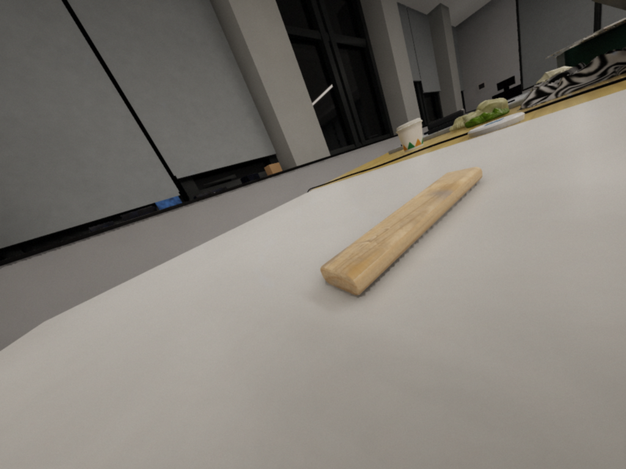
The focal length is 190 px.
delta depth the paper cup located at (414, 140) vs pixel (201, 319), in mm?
479 millimeters
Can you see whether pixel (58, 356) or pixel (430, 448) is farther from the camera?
Pixel (58, 356)
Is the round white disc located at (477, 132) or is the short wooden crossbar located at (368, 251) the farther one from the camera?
The round white disc
